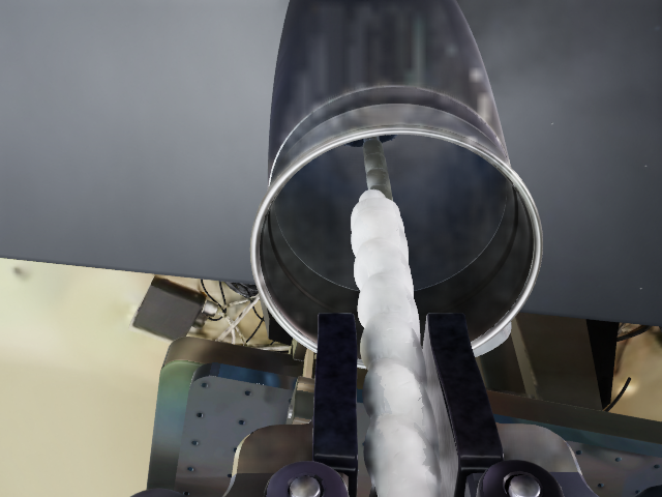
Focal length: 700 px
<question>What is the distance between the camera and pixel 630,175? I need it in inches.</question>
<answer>It's about 17.3 in away.</answer>
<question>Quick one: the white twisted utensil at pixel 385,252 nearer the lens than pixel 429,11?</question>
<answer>Yes</answer>
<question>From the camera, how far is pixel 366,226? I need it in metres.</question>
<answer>Depth: 0.166 m.</answer>
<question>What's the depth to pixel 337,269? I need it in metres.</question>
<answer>It's 0.261 m away.</answer>
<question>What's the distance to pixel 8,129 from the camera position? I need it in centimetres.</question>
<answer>Approximately 43.2 cm.</answer>
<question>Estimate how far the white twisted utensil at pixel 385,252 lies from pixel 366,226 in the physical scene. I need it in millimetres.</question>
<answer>Straight line: 14 mm.</answer>
